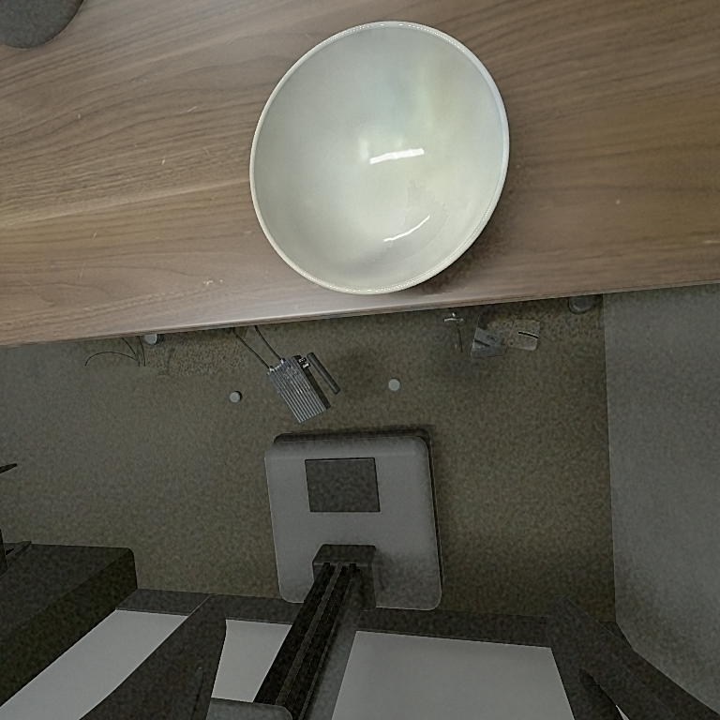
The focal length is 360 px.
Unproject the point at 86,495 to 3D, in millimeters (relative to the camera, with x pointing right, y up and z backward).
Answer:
(-1076, -533, -1430)

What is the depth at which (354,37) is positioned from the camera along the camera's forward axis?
0.199m

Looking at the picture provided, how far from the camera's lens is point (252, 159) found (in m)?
0.212

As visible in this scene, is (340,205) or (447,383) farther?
(447,383)

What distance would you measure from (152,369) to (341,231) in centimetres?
131.7

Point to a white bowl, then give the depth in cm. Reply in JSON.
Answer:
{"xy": [413, 151], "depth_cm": 24.2}

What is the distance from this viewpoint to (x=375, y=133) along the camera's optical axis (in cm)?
24.3

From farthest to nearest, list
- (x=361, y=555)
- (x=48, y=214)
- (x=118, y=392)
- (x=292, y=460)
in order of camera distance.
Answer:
(x=118, y=392) → (x=292, y=460) → (x=361, y=555) → (x=48, y=214)

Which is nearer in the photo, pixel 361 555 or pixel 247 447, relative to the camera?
pixel 361 555

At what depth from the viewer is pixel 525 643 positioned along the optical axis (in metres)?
1.008

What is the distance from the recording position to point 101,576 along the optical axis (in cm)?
126.5

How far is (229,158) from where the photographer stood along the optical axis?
28.3 centimetres

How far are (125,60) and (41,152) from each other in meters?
0.111

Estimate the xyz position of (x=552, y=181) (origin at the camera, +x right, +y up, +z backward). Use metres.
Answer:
(0.125, 0.116, -0.236)

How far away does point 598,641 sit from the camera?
79mm

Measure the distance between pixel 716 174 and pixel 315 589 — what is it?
932 millimetres

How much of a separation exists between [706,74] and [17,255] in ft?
1.764

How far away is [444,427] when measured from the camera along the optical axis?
111.8 centimetres
